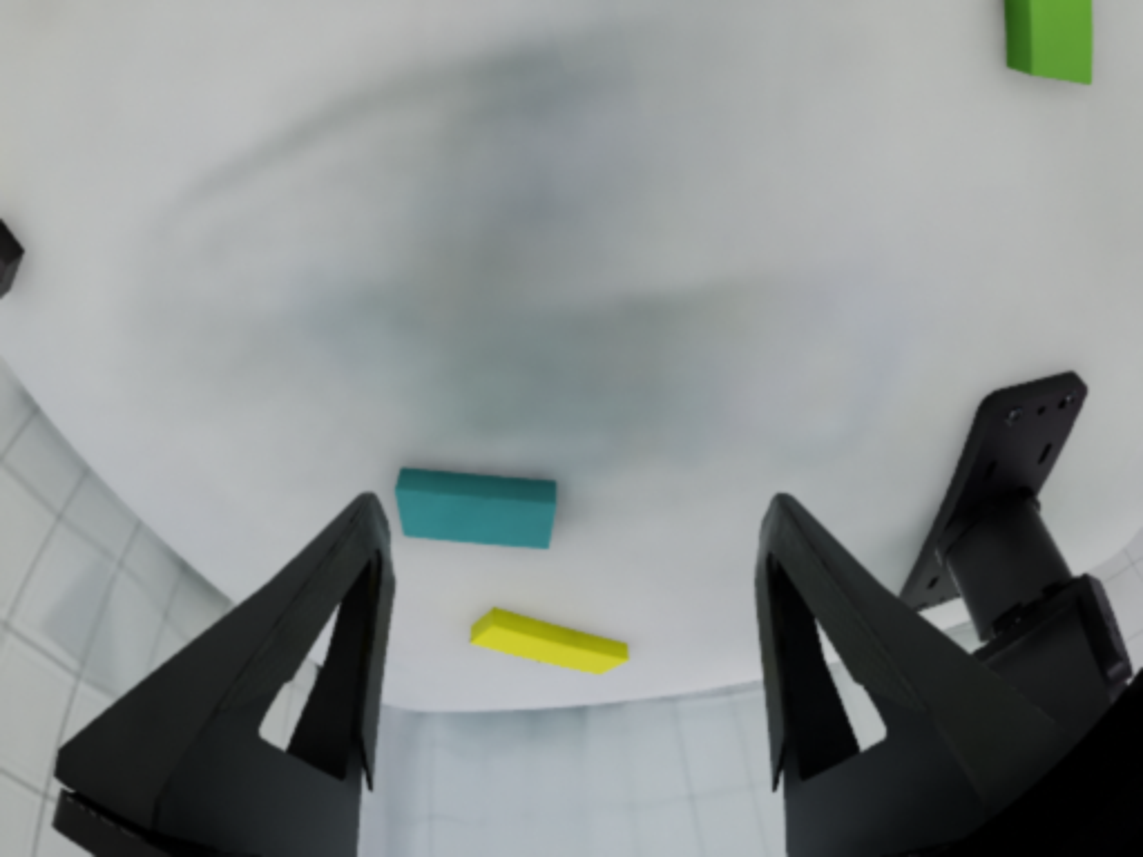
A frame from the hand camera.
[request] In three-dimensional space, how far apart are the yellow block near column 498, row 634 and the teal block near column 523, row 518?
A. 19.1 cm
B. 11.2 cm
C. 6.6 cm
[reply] B. 11.2 cm
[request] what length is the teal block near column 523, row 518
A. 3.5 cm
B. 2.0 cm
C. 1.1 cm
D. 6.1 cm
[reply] D. 6.1 cm
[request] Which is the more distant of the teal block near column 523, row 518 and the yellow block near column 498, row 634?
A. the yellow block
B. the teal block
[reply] A. the yellow block
